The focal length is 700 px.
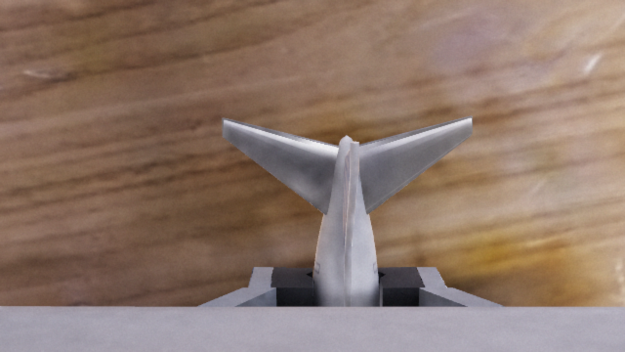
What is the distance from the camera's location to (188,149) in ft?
0.658

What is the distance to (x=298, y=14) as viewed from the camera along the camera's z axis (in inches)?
7.59

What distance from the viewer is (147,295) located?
210mm

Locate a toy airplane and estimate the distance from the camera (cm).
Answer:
(350, 273), 15.3 cm

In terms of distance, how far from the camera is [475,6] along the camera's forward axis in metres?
0.192

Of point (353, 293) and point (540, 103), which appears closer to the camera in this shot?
point (353, 293)

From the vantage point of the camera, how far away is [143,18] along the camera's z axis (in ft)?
0.634

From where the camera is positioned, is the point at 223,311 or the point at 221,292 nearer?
the point at 223,311

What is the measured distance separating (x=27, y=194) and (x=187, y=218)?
46mm

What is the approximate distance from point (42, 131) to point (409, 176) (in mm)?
109

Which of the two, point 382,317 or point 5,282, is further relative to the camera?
point 5,282

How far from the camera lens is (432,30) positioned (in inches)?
7.62

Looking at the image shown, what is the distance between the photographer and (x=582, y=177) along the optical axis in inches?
7.94

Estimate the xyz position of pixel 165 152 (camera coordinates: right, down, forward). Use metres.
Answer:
(-0.042, -0.007, 0.201)

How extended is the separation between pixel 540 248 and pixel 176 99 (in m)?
0.114

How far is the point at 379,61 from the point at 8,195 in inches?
4.45

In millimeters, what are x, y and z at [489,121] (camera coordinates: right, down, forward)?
(50, -15, 199)

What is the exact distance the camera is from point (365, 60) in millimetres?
195
